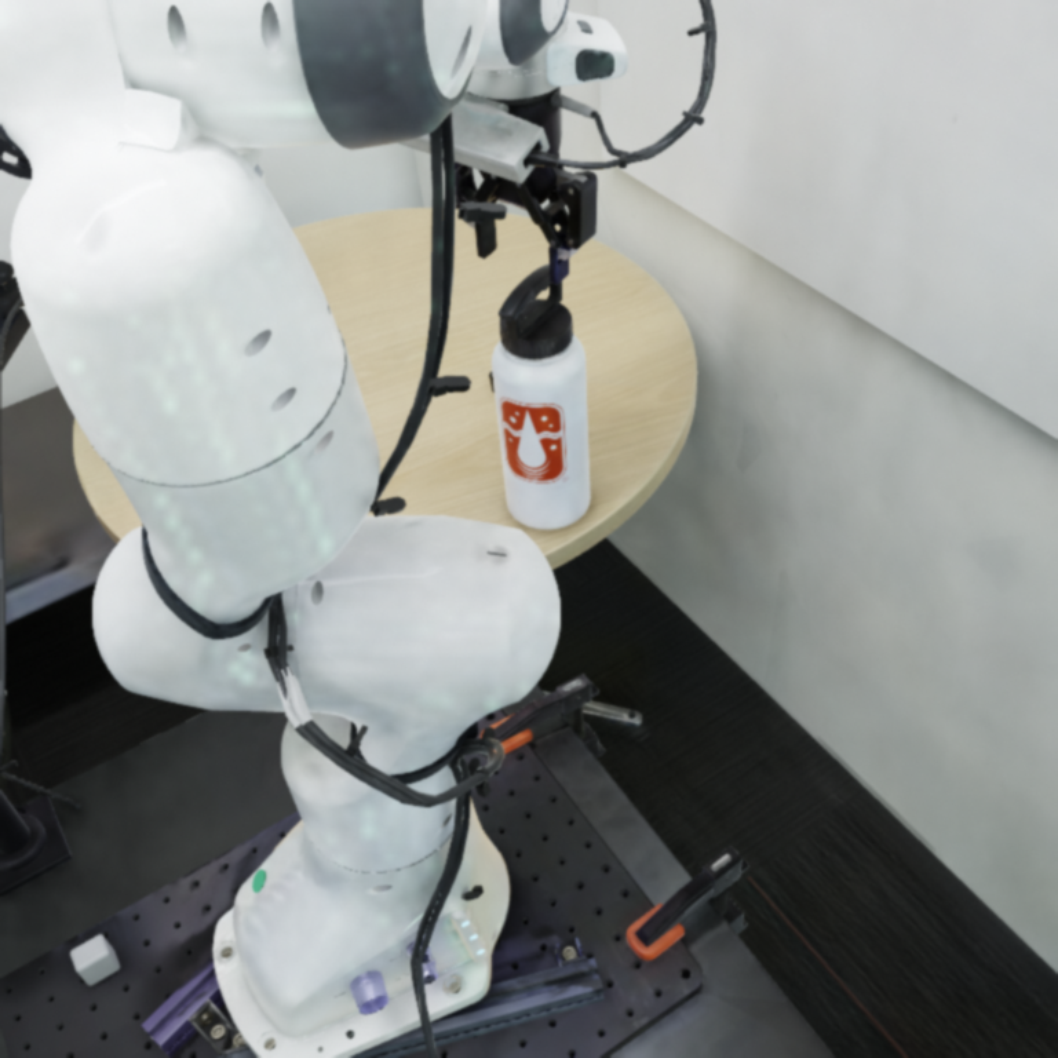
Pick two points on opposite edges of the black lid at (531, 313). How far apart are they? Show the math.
Actual size ≈ 7.4 cm
Edges: (522, 279), (544, 357)
Apparent size = √((544 − 522)² + (357 − 279)²) = 81 px
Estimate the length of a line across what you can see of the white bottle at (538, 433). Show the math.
Actual size ≈ 8.8 cm
Edges: (500, 435), (587, 431)
Apparent size = √((587 − 500)² + (435 − 431)²) = 87 px
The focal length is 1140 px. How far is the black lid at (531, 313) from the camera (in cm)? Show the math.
Distance = focal length × actual size / apparent size = 1140 × 7.4 / 81 = 104.1 cm
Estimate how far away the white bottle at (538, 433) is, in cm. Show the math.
Distance = focal length × actual size / apparent size = 1140 × 8.8 / 87 = 115.3 cm
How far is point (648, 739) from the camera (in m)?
1.82
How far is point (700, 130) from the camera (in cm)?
129.9
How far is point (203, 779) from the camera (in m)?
1.00
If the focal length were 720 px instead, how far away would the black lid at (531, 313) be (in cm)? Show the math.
Distance = focal length × actual size / apparent size = 720 × 7.4 / 81 = 65.8 cm
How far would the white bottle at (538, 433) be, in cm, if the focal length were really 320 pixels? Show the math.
Distance = focal length × actual size / apparent size = 320 × 8.8 / 87 = 32.4 cm
